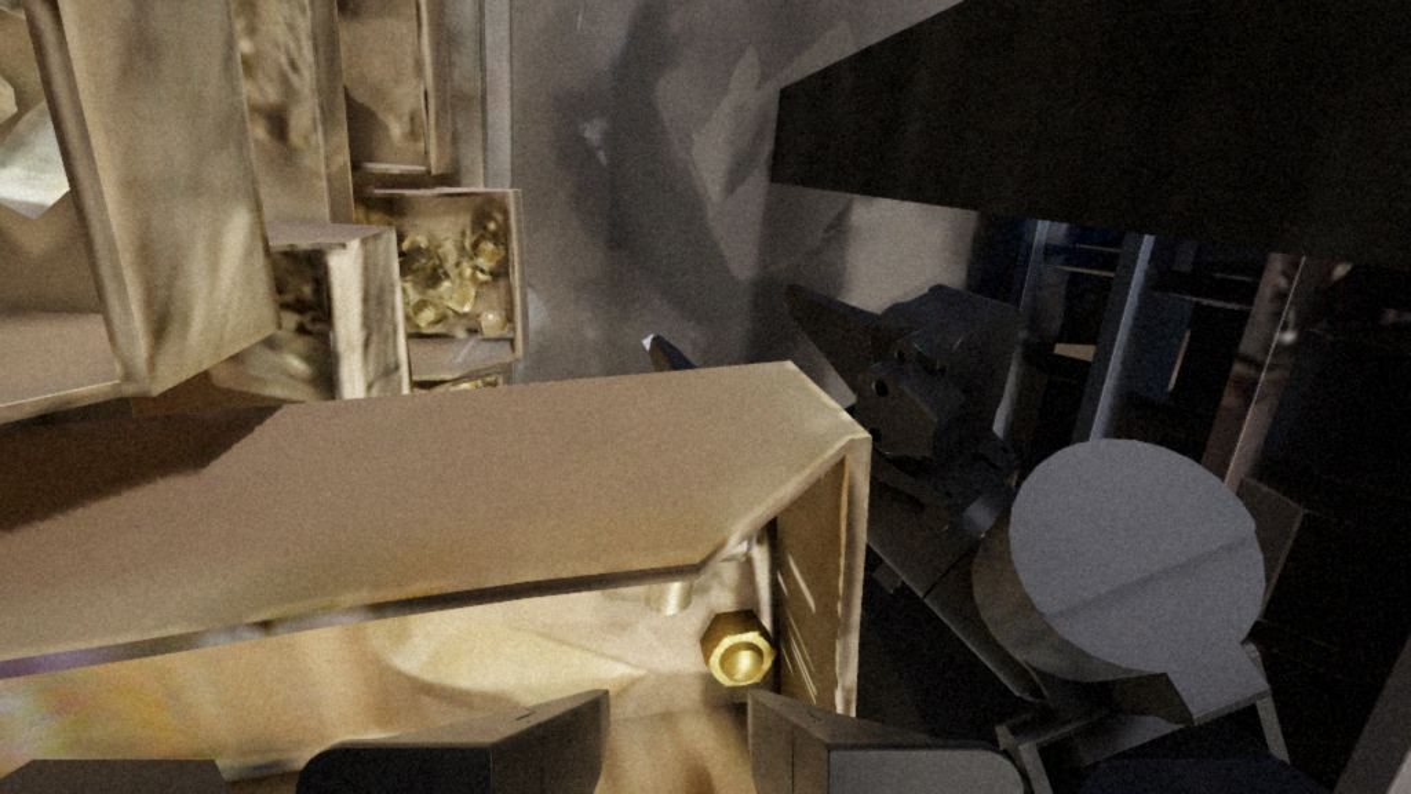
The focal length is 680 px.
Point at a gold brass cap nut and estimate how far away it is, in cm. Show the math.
Pixel: (724, 641)
Endpoints: (731, 612), (745, 683)
Size in the image = √((745 − 731)² + (683 − 612)²) = 72 px
Real size ≈ 2.2 cm
Depth = focal length × real size / size in the image = 680 × 2.2 / 72 = 20.8 cm
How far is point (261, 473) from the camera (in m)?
0.144
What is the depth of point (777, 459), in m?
0.138
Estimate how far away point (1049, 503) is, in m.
0.174
